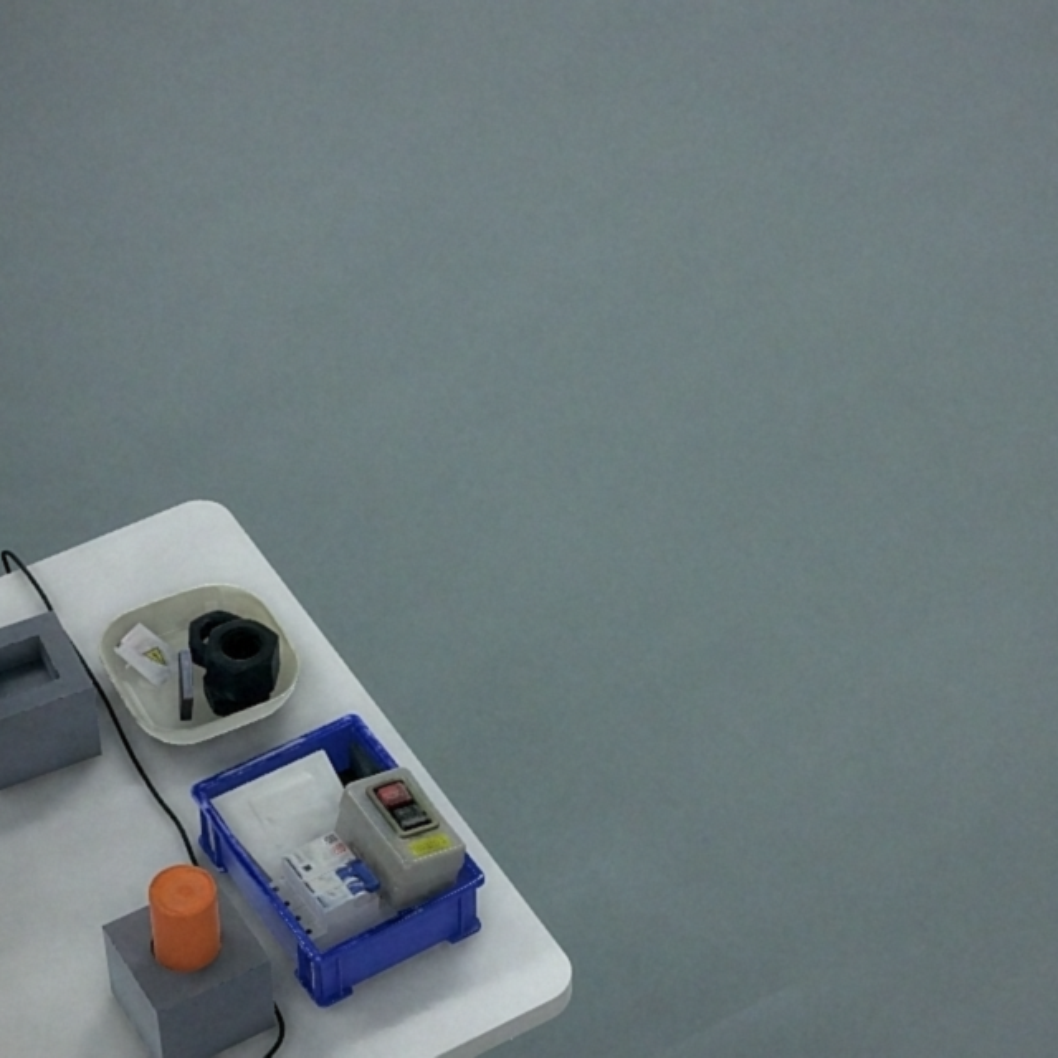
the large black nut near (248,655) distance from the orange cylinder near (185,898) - 1 ft
